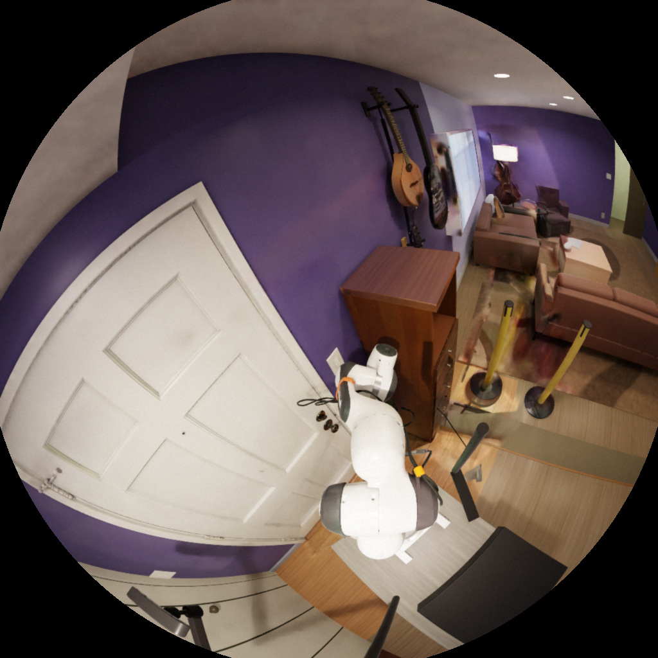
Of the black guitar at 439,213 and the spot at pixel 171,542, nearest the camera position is the spot at pixel 171,542.
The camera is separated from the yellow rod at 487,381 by 174 cm.
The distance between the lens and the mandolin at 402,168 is 95 cm.
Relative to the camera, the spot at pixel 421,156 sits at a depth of 135 cm.
